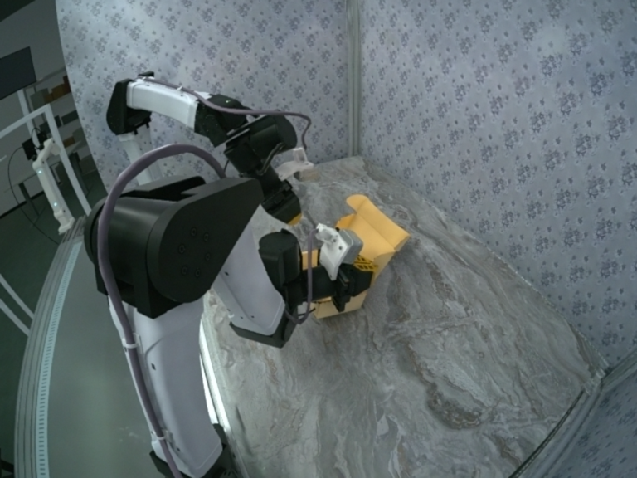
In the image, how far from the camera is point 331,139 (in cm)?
109.7

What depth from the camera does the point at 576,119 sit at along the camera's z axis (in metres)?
0.345

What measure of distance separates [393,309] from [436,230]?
1.002ft

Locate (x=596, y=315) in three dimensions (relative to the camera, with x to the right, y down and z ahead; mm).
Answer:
(631, 174, 390)

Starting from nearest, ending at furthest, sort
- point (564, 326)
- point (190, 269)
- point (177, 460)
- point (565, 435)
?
point (190, 269)
point (177, 460)
point (565, 435)
point (564, 326)

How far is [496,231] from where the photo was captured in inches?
25.39

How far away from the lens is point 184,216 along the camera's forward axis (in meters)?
0.145

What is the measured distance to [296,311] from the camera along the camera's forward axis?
1.310 ft

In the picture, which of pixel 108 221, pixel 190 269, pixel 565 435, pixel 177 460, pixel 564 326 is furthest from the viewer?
pixel 564 326

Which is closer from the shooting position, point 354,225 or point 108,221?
point 108,221

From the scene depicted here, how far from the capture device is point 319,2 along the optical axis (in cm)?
73.1

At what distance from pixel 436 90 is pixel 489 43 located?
8.98 inches

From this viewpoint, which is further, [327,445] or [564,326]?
[564,326]

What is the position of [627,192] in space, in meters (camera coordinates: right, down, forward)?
(0.577, -0.086, 0.284)

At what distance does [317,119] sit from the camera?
1.019 meters

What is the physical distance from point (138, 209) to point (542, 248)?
2.447 ft

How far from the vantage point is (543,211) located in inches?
19.34

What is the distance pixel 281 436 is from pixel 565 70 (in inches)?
33.00

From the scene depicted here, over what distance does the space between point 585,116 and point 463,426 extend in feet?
1.995

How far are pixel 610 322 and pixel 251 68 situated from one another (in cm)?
123.5

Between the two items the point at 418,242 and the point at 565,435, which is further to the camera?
the point at 418,242

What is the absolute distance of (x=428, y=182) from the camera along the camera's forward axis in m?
0.844

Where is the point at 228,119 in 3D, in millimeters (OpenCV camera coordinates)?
(-145, -192, 407)
